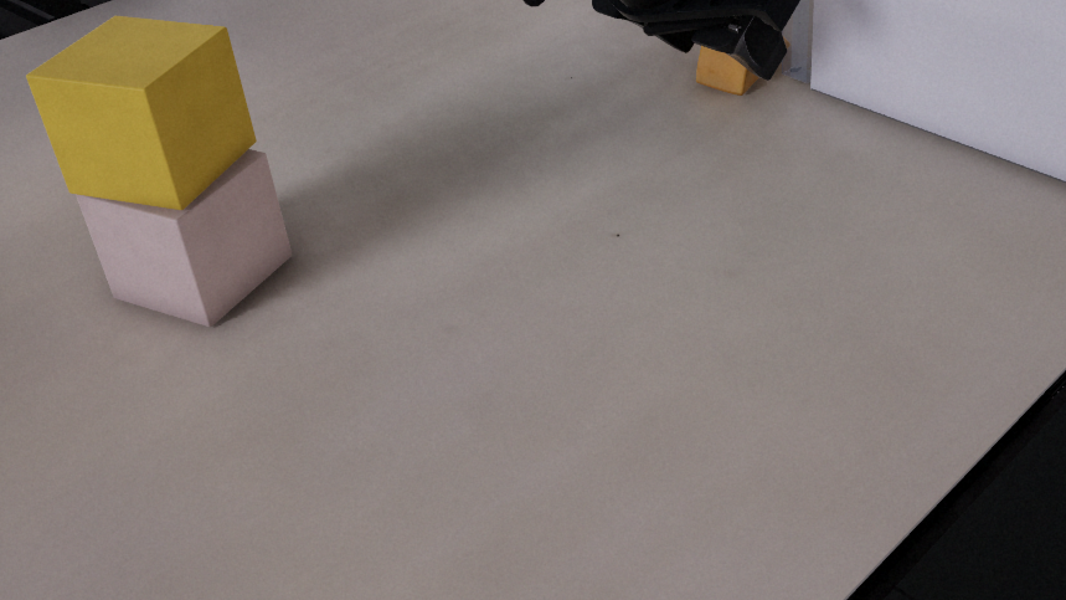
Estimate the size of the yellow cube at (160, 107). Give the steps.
Actual size: about 8.4 cm
Edges: (53, 148), (240, 78)
Size in pixels = sqrt((240 - 53)^2 + (148 - 78)^2) = 200 px
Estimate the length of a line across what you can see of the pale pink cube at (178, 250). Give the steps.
Actual size: about 8.3 cm
Edges: (104, 270), (283, 223)
Size in pixels = sqrt((283 - 104)^2 + (270 - 223)^2) = 185 px
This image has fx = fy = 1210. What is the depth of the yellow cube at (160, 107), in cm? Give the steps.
Depth = focal length * actual size / size in pixels = 1210 * 8.4 / 200 = 50.8 cm
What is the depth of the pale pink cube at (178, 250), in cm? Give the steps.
Depth = focal length * actual size / size in pixels = 1210 * 8.3 / 185 = 54.3 cm
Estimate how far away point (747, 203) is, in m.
0.61
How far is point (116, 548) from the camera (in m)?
0.45
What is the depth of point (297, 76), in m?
0.76
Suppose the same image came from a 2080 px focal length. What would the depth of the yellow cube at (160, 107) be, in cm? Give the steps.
Depth = focal length * actual size / size in pixels = 2080 * 8.4 / 200 = 87.4 cm
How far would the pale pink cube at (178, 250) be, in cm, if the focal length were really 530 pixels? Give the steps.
Depth = focal length * actual size / size in pixels = 530 * 8.3 / 185 = 23.8 cm
